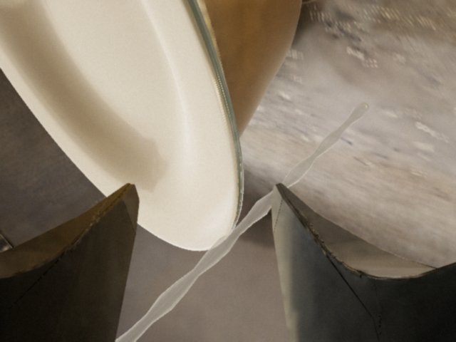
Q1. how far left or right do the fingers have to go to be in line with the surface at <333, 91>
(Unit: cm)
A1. 6.4 cm right.

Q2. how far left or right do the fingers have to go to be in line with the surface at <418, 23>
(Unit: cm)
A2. 8.4 cm right.

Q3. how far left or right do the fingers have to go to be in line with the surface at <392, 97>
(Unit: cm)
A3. 8.5 cm right.

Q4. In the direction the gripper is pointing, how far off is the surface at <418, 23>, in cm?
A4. 5.8 cm.

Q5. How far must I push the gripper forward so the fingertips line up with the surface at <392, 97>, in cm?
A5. 5.6 cm.

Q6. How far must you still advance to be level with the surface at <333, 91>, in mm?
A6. 74 mm.

